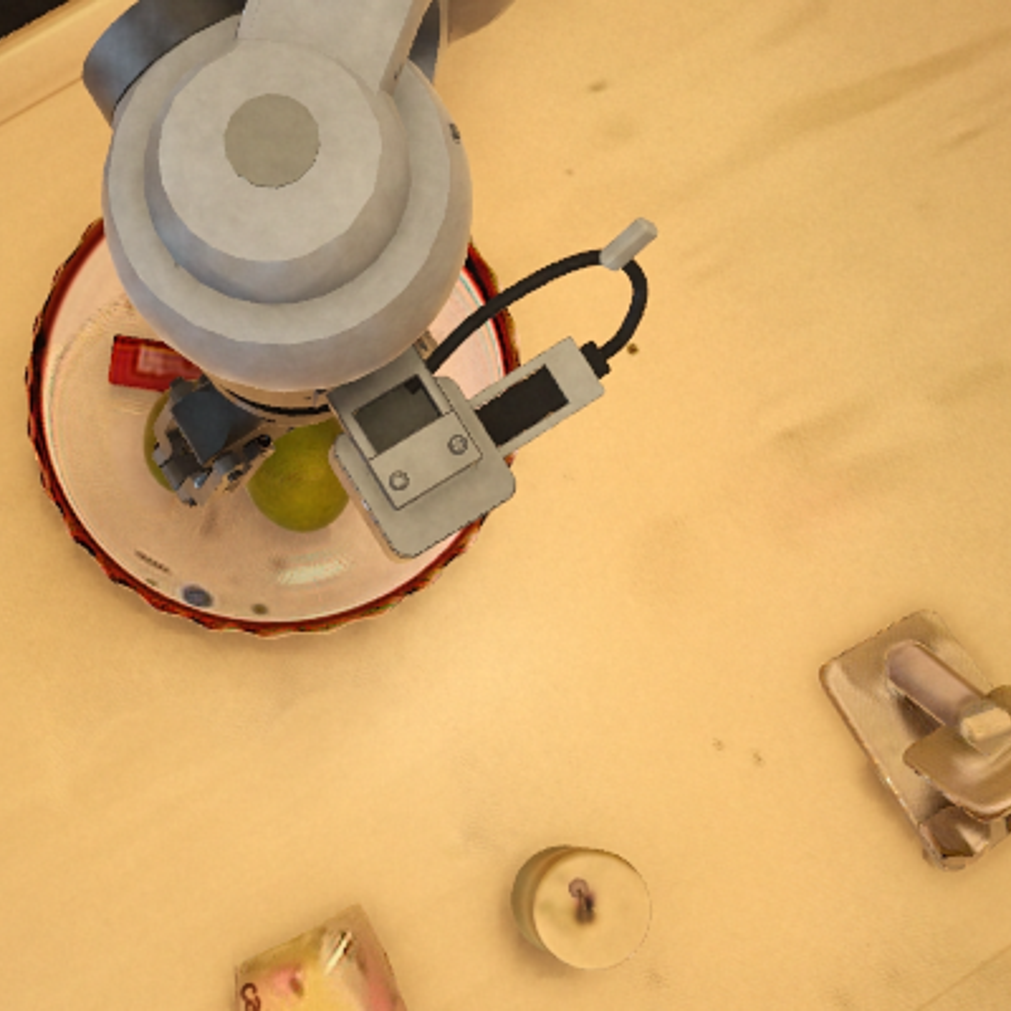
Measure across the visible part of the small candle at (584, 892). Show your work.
True span ≈ 4.8 cm
Edges: (562, 960), (599, 849)
Apparent span = √((599 − 562)² + (960 − 849)²) = 117 px
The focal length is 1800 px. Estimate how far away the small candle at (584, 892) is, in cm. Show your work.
Distance = focal length × true span / apparent span = 1800 × 4.8 / 117 = 73.8 cm
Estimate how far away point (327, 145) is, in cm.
41.4
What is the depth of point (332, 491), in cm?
80.2
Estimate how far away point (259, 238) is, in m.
0.414
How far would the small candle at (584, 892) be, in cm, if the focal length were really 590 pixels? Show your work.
Distance = focal length × true span / apparent span = 590 × 4.8 / 117 = 24.2 cm
